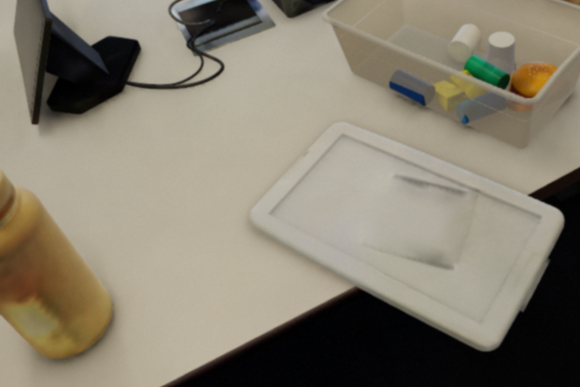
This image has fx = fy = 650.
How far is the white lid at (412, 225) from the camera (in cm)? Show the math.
Real span ~ 33.6 cm
Edges: (294, 164), (535, 288)
Span in the image = sqrt((535 - 294)**2 + (288 - 164)**2) = 271 px
Depth = focal length * real span / span in the image = 650 * 33.6 / 271 = 80.6 cm
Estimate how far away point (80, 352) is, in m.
0.706
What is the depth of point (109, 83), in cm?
99.7
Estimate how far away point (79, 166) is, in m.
0.906
